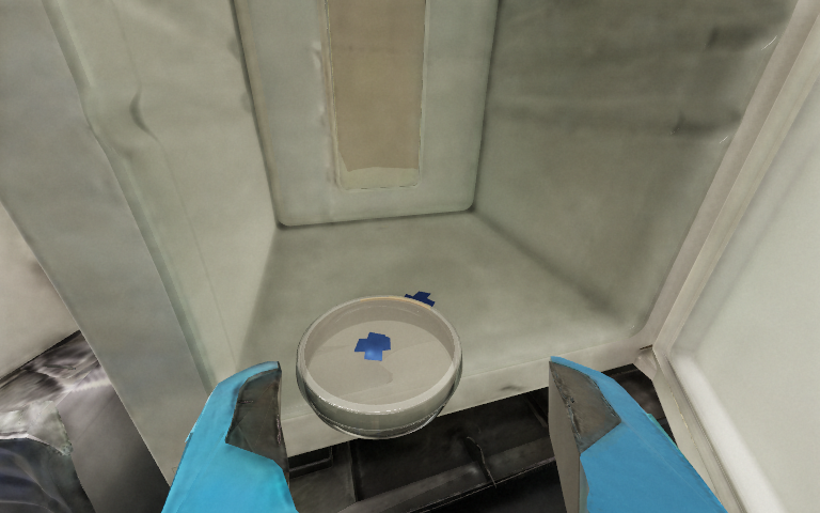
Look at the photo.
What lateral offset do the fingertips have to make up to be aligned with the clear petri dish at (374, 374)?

22 mm to the left

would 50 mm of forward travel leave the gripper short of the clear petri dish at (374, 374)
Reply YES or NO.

NO

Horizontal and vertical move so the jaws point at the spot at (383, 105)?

34 mm to the left / 201 mm up

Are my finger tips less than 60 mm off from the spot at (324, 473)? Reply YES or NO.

NO

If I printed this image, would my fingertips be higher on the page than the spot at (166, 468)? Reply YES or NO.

YES

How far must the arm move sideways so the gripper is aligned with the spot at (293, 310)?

93 mm to the left

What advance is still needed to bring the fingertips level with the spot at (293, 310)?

~99 mm

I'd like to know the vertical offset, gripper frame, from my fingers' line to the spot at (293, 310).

4 mm up

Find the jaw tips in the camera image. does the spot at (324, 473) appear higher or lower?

lower

